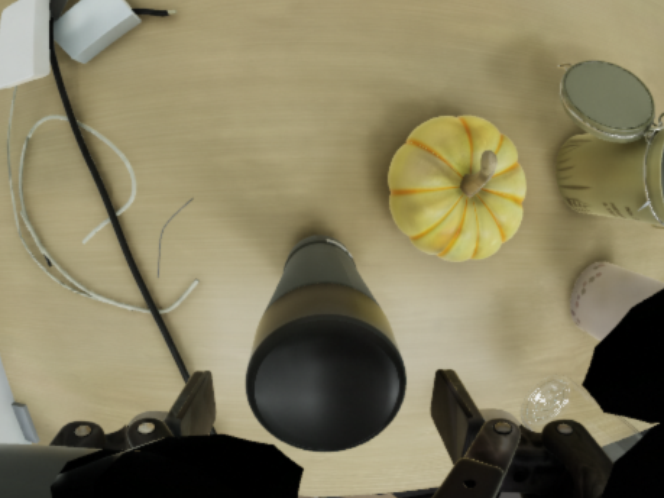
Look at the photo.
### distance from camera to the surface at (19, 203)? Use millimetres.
333

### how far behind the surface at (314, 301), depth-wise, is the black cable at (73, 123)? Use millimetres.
159

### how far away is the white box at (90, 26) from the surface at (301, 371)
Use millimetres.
395

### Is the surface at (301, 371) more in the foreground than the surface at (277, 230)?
yes

